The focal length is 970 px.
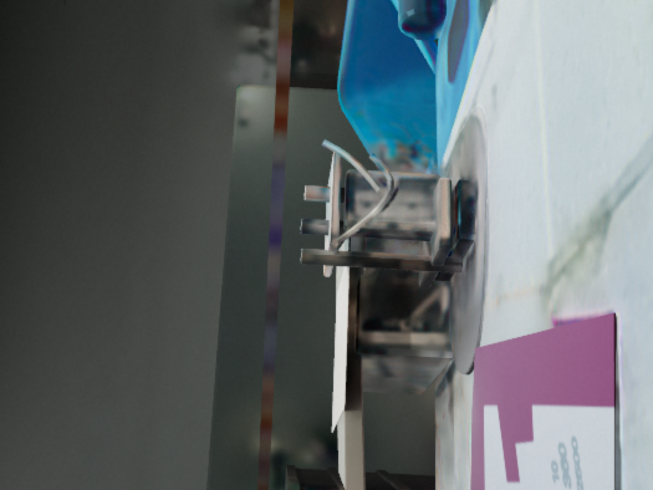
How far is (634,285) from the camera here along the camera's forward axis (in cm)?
56.4

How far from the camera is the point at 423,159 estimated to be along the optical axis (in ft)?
6.077

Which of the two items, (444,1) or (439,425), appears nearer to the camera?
(439,425)

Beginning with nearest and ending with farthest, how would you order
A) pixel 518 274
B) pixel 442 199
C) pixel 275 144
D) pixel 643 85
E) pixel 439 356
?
1. pixel 275 144
2. pixel 643 85
3. pixel 518 274
4. pixel 442 199
5. pixel 439 356

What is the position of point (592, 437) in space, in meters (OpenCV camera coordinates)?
(0.167, 0.120, 0.615)

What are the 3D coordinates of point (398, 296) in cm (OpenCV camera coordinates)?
(8.8, 6.3, 118.8)

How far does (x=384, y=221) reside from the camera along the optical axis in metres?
1.079

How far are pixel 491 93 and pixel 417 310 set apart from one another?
29.6 cm

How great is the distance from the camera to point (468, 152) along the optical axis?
1.124 meters

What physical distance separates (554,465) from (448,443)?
513 millimetres

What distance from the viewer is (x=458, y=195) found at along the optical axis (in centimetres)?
106.9

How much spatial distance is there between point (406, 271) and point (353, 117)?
0.816 meters

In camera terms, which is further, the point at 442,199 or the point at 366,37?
the point at 366,37

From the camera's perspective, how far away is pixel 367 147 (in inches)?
74.44

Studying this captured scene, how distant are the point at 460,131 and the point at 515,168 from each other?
30.7cm

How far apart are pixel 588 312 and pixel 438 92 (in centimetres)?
88.1

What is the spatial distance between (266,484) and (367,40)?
1935mm

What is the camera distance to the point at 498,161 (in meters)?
0.966

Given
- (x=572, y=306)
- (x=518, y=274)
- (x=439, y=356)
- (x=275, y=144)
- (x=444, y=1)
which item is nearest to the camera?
(x=275, y=144)

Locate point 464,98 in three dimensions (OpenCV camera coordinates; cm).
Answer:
(16.5, -17.4, 117.2)

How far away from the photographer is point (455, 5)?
4.501 feet

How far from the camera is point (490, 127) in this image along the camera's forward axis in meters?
1.012

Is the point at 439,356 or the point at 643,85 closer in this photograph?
the point at 643,85
